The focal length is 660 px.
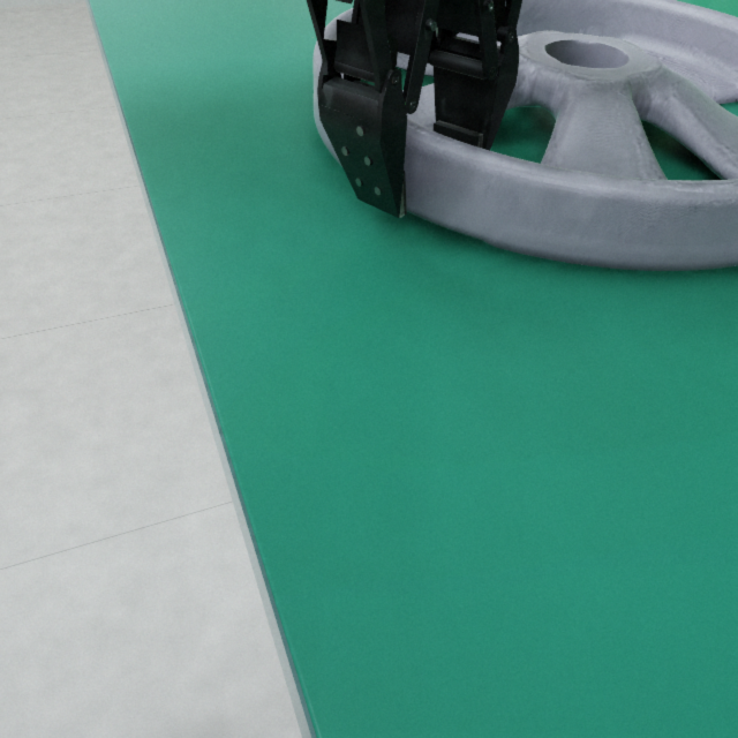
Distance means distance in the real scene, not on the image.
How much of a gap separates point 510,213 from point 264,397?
12.8 cm

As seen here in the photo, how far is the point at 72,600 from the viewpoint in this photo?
3.427ft

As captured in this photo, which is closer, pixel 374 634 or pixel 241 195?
pixel 374 634

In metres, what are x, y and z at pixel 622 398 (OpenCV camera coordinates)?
(0.086, 0.010, 0.223)

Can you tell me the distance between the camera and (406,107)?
0.244 m

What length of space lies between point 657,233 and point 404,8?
5.09 inches

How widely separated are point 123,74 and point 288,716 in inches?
33.79

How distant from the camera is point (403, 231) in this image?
0.293 m

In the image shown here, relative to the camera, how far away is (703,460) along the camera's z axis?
0.205 metres

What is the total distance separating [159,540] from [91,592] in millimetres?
129

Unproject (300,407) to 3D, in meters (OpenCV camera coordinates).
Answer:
(-0.022, 0.013, 0.215)

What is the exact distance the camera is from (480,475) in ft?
0.649

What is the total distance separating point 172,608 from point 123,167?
1495 mm

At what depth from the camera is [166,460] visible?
124.8cm

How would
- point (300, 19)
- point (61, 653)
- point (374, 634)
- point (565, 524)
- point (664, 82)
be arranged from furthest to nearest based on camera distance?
point (61, 653) → point (300, 19) → point (664, 82) → point (565, 524) → point (374, 634)

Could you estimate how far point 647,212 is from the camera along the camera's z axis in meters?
0.255

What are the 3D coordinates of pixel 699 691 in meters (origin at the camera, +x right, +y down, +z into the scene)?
(0.078, 0.076, 0.155)

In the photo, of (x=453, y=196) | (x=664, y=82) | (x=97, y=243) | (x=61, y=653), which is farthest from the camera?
(x=97, y=243)

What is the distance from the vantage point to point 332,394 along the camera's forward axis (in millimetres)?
219

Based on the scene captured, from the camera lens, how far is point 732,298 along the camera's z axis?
267 millimetres

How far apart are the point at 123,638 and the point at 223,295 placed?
92.6 cm

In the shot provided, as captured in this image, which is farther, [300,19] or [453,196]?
[300,19]
